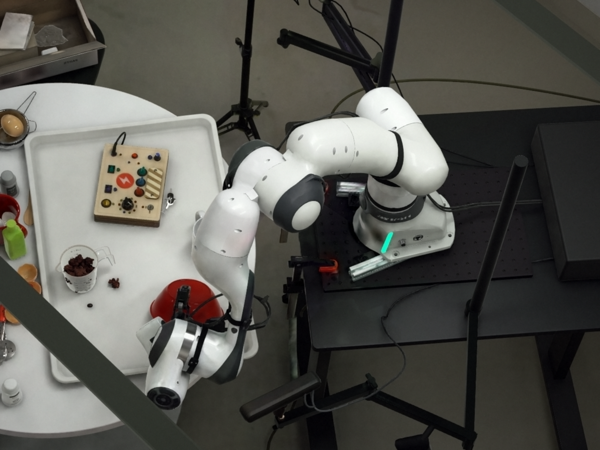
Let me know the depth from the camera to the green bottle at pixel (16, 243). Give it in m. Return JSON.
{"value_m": 4.05}
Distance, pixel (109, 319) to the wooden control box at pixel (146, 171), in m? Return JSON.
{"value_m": 0.38}
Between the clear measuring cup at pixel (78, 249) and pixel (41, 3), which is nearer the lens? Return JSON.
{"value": "clear measuring cup at pixel (78, 249)"}
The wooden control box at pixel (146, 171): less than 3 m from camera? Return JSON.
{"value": false}
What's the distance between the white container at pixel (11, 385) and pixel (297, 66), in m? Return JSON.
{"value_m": 1.77}
